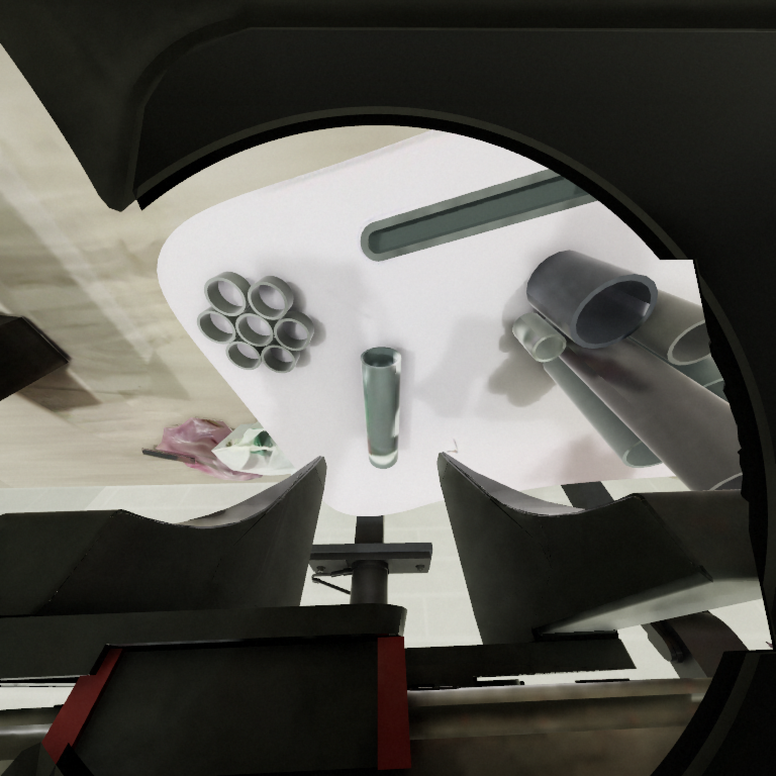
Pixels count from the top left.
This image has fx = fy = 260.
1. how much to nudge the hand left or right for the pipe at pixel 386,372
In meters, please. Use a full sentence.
With respect to the gripper tips, the lateral displacement of the pipe at pixel 386,372 is 0.005 metres right.
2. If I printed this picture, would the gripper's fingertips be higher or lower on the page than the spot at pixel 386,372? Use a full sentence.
The gripper's fingertips are lower in the picture.
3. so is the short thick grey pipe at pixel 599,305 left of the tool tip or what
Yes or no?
no
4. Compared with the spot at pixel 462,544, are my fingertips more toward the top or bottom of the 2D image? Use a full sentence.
The fingertips are nearer the top of the 2D image than the spot at pixel 462,544.
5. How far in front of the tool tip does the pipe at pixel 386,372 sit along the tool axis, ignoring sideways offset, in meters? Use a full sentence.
The approach-axis offset between the TCP and the pipe at pixel 386,372 is 0.066 metres.
